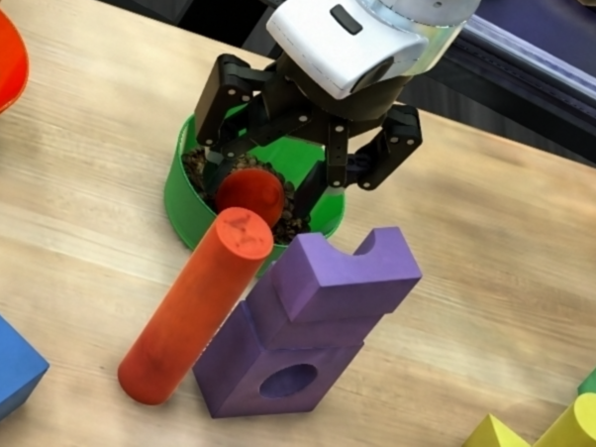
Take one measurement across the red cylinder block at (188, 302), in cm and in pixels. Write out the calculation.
Physical size ~ 3.7 cm
Opposite edges: (169, 289), (221, 324)
Size in the image = sqrt((221 - 169)**2 + (324 - 289)**2) = 63 px
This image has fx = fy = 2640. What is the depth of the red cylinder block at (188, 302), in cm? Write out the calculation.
Depth = focal length * physical size / size in the image = 2640 * 3.7 / 63 = 155.0 cm
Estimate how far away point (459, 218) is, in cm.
184.3
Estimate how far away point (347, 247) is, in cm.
177.4
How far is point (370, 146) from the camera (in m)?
1.696
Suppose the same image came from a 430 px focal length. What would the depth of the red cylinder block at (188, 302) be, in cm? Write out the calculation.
Depth = focal length * physical size / size in the image = 430 * 3.7 / 63 = 25.3 cm
